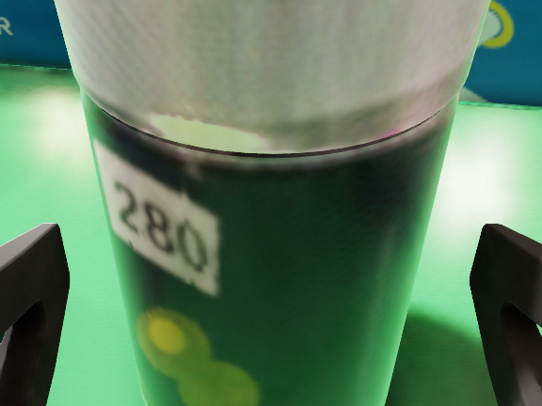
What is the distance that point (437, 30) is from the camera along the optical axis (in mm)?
77

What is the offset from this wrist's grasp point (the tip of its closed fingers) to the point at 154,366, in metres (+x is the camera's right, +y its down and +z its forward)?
(-0.023, 0.025, 0.010)

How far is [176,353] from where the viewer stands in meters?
0.12

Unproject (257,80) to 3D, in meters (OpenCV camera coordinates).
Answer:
(-0.002, -0.014, 0.073)

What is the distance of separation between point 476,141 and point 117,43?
20.1 cm

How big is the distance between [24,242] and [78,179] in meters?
0.13

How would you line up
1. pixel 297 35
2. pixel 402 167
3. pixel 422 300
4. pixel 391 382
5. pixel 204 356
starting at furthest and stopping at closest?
1. pixel 422 300
2. pixel 391 382
3. pixel 204 356
4. pixel 402 167
5. pixel 297 35

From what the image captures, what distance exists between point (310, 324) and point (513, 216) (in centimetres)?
13.5

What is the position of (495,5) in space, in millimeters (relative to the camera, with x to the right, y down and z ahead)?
(86, -76, 244)

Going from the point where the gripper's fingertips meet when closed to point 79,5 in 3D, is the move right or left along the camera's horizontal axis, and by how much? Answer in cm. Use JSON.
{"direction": "left", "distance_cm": 2.4}

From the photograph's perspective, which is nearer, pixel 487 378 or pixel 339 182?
pixel 339 182

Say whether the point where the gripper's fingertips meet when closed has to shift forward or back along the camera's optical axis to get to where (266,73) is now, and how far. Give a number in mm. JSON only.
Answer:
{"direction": "back", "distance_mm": 44}

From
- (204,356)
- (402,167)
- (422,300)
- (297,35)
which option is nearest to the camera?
(297,35)

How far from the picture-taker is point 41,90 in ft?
0.91

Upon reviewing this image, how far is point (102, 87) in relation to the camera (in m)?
0.09

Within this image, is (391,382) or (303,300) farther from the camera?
(391,382)

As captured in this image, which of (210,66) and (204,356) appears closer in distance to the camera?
(210,66)

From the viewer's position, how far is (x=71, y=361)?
0.17 meters

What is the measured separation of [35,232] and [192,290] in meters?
0.03

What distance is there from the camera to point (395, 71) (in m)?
0.08

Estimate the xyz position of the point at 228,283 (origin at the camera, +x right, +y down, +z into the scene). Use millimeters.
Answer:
(-7, 13, 98)

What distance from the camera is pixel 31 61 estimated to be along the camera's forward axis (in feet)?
0.95

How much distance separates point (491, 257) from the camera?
0.360 feet

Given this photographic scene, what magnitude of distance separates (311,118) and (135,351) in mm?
81

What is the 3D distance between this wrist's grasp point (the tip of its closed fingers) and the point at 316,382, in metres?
0.03

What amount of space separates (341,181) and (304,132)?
0.01 meters

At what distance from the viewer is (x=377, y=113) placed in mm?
80
